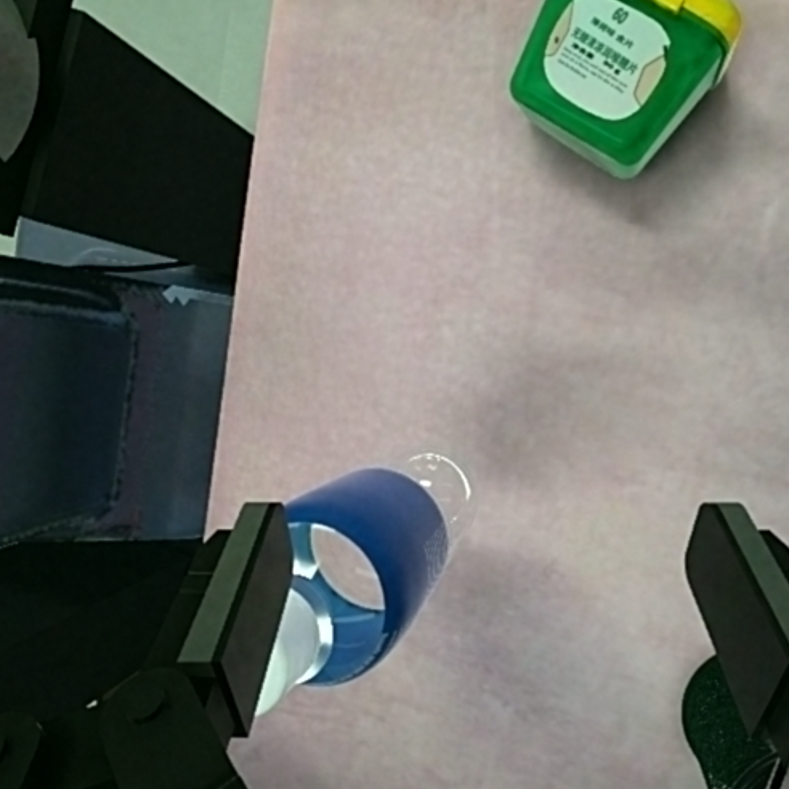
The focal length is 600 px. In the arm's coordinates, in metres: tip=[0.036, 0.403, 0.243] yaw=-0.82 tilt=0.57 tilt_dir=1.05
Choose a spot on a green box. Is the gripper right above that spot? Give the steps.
Green box: at (597, 55)
Where the gripper would land: (539, 423)
Gap right in the picture: about 0.028 m
Gap up in the picture: about 0.172 m
Picture right, in the arm's axes = (cos(yaw), sin(yaw)) = (cos(-0.82), sin(-0.82)) = (0.682, -0.731)
Picture up, in the arm's axes = (-sin(yaw), cos(yaw)) = (0.731, 0.682)
Move = gap right * picture right + gap up * picture up = 0.028 * (0.682, -0.731) + 0.172 * (0.731, 0.682) = (0.145, 0.097) m
Target = tip + move = (0.036, 0.403) + (0.145, 0.097) = (0.181, 0.500) m
Distance to move = sqrt(0.145^2 + 0.097^2) = 0.174 m
Lined up (within 0.02 m)? 0.174 >= 0.02, so no
